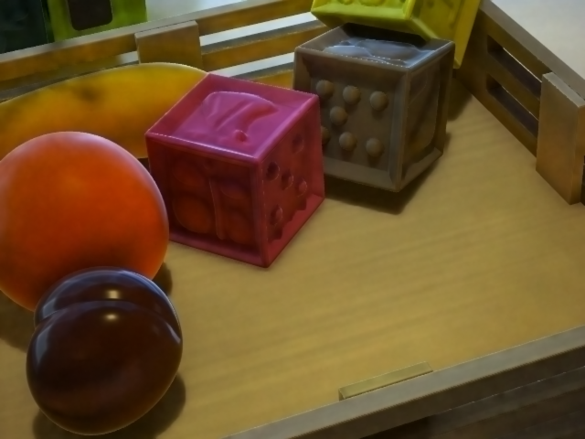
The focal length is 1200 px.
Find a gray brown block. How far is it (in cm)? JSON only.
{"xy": [377, 84], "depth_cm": 50.2}
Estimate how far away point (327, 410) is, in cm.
35.9
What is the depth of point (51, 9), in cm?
64.5
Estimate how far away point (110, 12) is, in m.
0.637
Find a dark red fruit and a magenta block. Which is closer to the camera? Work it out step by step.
Dark red fruit: at (105, 320), depth ≈ 40.3 cm
Magenta block: at (262, 189), depth ≈ 47.1 cm
Comparison: 40.3 < 47.1
Closer to the camera: dark red fruit
